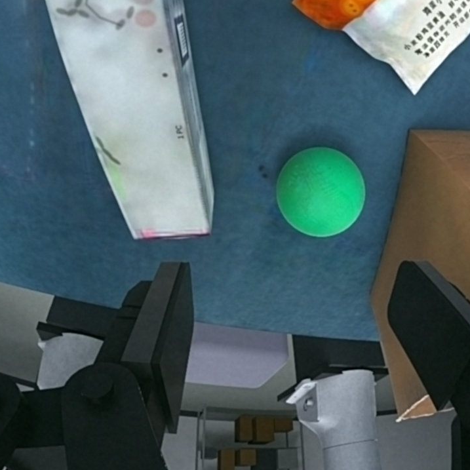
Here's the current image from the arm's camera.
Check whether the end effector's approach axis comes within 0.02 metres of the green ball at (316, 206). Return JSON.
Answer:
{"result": false}
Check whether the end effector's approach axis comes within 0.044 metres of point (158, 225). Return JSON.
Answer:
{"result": false}
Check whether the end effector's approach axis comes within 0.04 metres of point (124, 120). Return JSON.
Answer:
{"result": false}
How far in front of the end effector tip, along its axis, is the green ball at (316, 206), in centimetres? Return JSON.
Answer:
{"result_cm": 11.3}
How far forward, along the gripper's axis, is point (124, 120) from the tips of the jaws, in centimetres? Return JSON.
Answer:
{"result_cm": 10.7}
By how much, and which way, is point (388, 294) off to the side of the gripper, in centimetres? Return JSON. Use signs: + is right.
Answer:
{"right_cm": 13.9}
